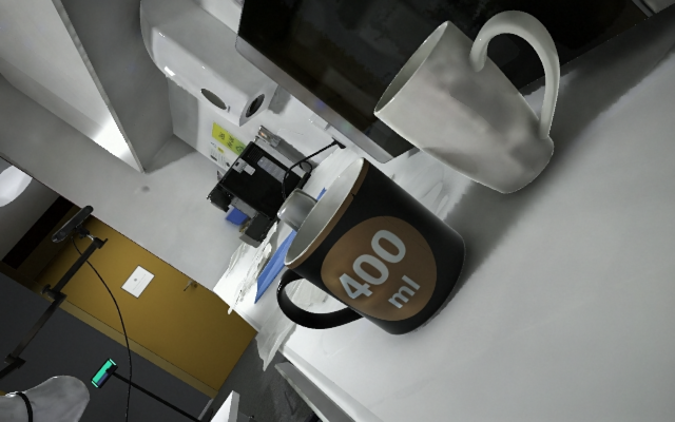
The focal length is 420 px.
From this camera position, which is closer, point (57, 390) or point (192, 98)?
point (57, 390)

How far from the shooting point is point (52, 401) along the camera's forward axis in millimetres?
850

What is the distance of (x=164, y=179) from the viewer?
7.474 ft

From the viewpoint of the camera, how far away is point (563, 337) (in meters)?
0.175

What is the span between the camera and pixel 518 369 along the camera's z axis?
18.4cm

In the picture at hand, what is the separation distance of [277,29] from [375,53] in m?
0.117

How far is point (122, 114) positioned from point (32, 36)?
1.460 feet

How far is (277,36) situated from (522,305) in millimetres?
365

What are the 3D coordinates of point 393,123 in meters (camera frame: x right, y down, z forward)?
(0.035, -0.054, 0.263)

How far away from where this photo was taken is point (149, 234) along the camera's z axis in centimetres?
221.8

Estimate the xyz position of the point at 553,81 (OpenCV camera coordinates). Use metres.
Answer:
(0.116, -0.069, 0.227)

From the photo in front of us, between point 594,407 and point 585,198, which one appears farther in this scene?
point 585,198

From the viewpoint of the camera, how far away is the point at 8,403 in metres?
0.791

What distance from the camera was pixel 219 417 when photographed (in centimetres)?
116.7

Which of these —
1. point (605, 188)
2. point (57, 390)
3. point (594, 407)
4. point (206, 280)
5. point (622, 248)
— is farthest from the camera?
point (206, 280)

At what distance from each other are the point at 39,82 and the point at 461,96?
1.842 meters

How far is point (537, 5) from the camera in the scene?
263 mm
